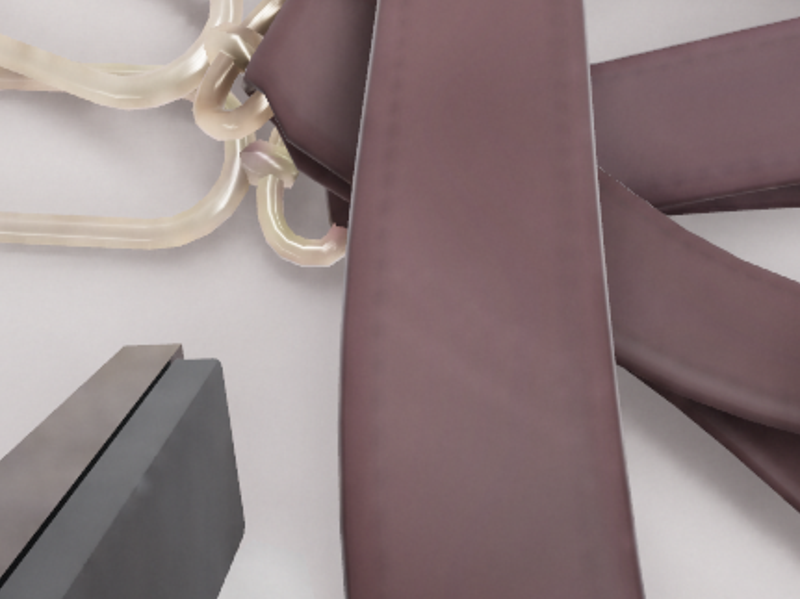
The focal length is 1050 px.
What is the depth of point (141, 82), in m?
0.120
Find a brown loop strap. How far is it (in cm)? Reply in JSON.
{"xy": [476, 2], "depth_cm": 9.7}
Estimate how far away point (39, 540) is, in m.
0.051
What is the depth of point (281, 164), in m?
0.127
